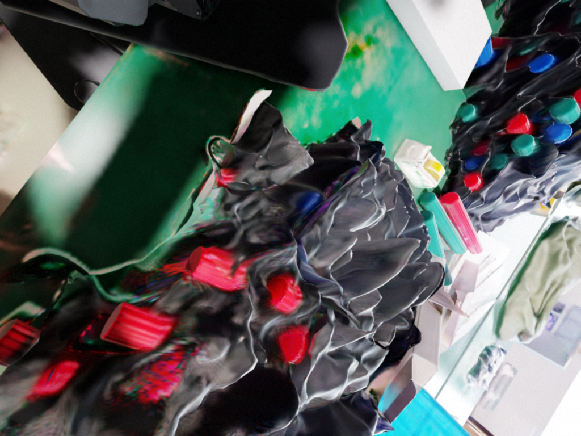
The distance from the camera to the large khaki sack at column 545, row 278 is 1346 millimeters.
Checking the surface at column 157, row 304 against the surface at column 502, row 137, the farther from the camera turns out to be the surface at column 502, row 137.
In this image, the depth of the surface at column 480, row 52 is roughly 507 millimeters.
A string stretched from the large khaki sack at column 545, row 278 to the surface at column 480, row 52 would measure 1444 millimeters.
